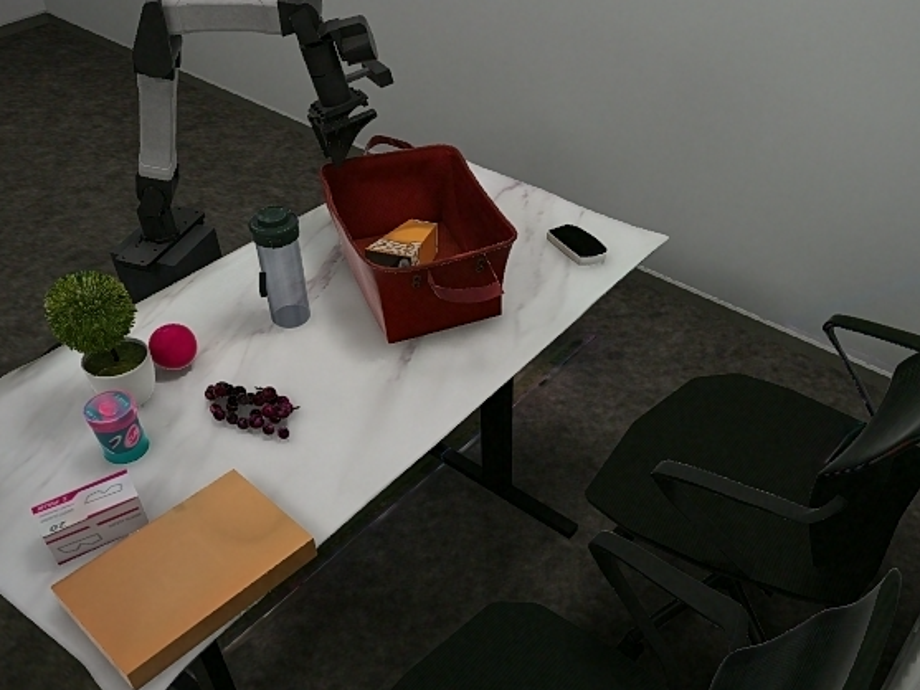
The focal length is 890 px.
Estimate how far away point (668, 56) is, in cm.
238.4
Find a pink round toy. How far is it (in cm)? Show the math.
Location: (179, 349)
Edge pixels: (173, 323), (173, 369)
Size in pixels = 369 − 323 = 46 px
Actual size ≈ 7.3 cm
Distance from the camera = focal length × actual size / size in pixels = 890 × 7.3 / 46 = 141.2 cm
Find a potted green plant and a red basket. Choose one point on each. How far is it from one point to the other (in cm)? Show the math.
Potted green plant: pixel (76, 307), depth ≈ 123.4 cm
Red basket: pixel (484, 245), depth ≈ 157.2 cm
Offset across the image ≈ 56.7 cm
Depth offset = 157.2 − 123.4 = 33.8 cm
Distance = √(offset across the image² + depth offset²) = √(56.7² + 33.8²) = 66.0 cm
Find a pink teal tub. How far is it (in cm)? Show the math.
Location: (116, 430)
Edge pixels: (103, 392), (129, 461)
Size in pixels = √((129 − 103)² + (461 − 392)²) = 74 px
Actual size ≈ 10.6 cm
Distance from the camera = focal length × actual size / size in pixels = 890 × 10.6 / 74 = 127.5 cm
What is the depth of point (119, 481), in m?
1.198
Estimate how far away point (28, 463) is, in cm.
129.9
